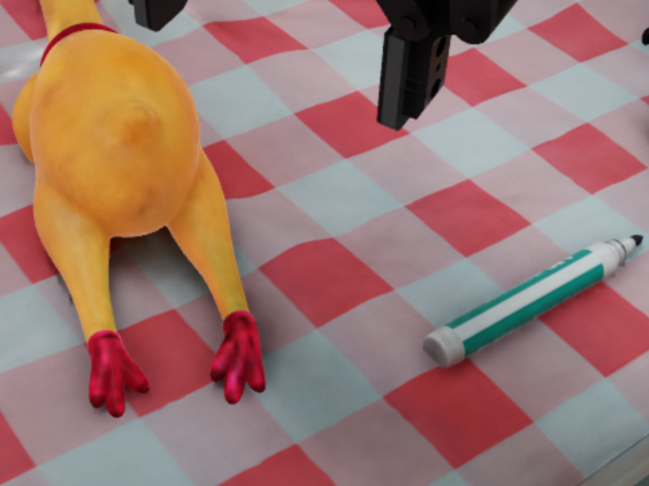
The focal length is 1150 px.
As far as I can tell, point x=286, y=450 is 40.7 centimeters from the camera.
As far as I can tell, the orange rubber chicken at pixel x=108, y=133 is 43.9 centimeters from the camera.
As far as I can tell, point x=434, y=204 is 52.1 centimeters from the camera.
As far as I can tell, point x=625, y=31 is 65.2 centimeters from the camera.
